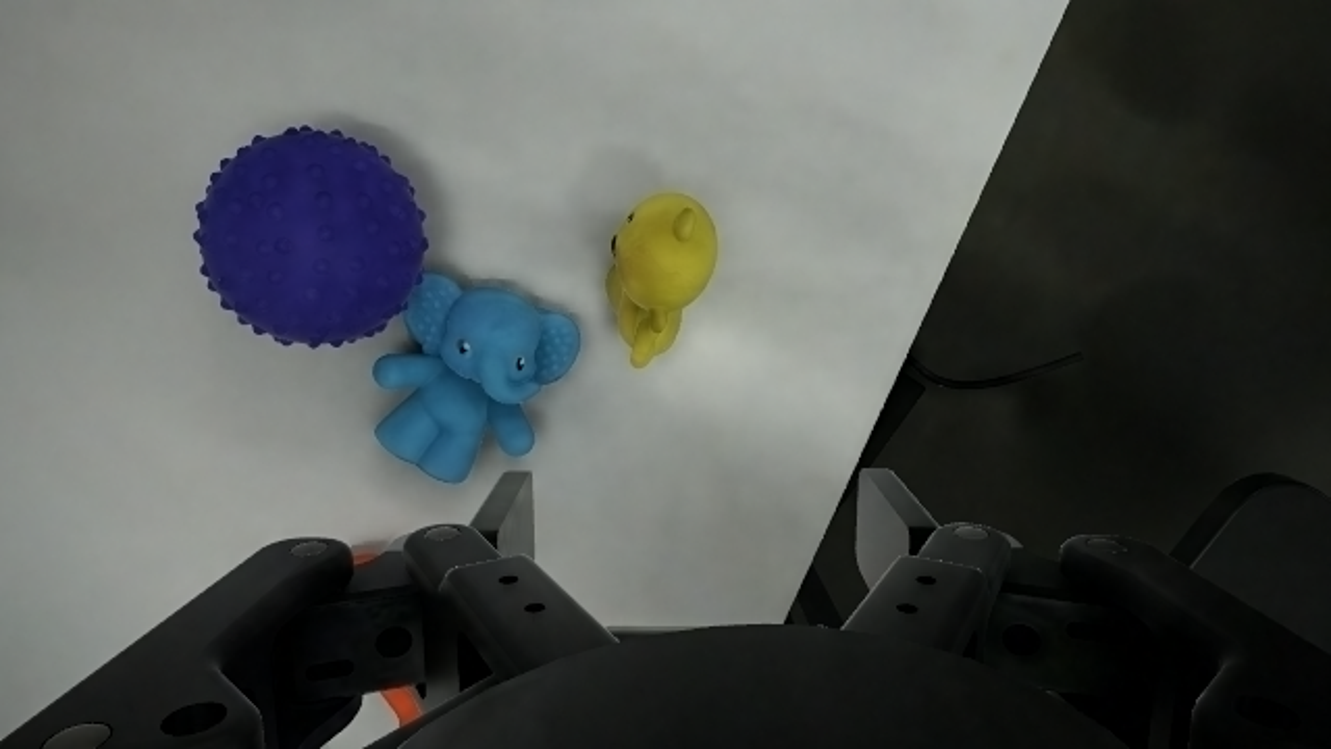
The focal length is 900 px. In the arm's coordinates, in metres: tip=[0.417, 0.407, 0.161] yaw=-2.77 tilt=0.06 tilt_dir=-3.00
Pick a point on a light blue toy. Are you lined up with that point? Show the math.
Light blue toy: pixel (454, 396)
Going straight down, the gripper lands at: (654, 349)
Error right in the picture ≈ -0.085 m
Error up in the picture ≈ -0.020 m
Picture right, in the arm's axes = (cos(yaw), sin(yaw)) = (cos(-2.77), sin(-2.77)) = (-0.932, -0.363)
Picture up, in the arm's axes = (-sin(yaw), cos(yaw)) = (0.363, -0.932)
Move = error right × picture right + error up × picture up = -0.085 × (-0.932, -0.363) + (-0.020) × (0.363, -0.932) = (0.072, 0.049) m
Goal = tip + move = (0.417, 0.407) + (0.072, 0.049) = (0.489, 0.456) m
Distance to move = √(0.072² + 0.049²) = 0.087 m
Lined up (within 0.02 m)? 0.087 ≥ 0.02, so no
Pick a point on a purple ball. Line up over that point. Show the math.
Purple ball: pixel (296, 256)
Going straight down, the gripper lands at: (654, 349)
Error right in the picture ≈ -0.128 m
Error up in the picture ≈ 0.043 m
Picture right, in the arm's axes = (cos(yaw), sin(yaw)) = (cos(-2.77), sin(-2.77)) = (-0.932, -0.363)
Picture up, in the arm's axes = (-sin(yaw), cos(yaw)) = (0.363, -0.932)
Move = error right × picture right + error up × picture up = -0.128 × (-0.932, -0.363) + 0.043 × (0.363, -0.932) = (0.135, 0.006) m
Goal = tip + move = (0.417, 0.407) + (0.135, 0.006) = (0.552, 0.413) m
Distance to move = √(0.135² + 0.006²) = 0.135 m
Lined up already (within 0.02 m)? 0.135 ≥ 0.02, so no
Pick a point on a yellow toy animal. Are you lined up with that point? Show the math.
Yellow toy animal: pixel (658, 244)
Going straight down, the gripper lands at: (654, 349)
Error right in the picture ≈ -0.001 m
Error up in the picture ≈ 0.048 m
Picture right, in the arm's axes = (cos(yaw), sin(yaw)) = (cos(-2.77), sin(-2.77)) = (-0.932, -0.363)
Picture up, in the arm's axes = (-sin(yaw), cos(yaw)) = (0.363, -0.932)
Move = error right × picture right + error up × picture up = -0.001 × (-0.932, -0.363) + 0.048 × (0.363, -0.932) = (0.018, -0.044) m
Goal = tip + move = (0.417, 0.407) + (0.018, -0.044) = (0.435, 0.363) m
Distance to move = √(0.018² + (-0.044)²) = 0.048 m
Lined up (within 0.02 m)? 0.048 ≥ 0.02, so no
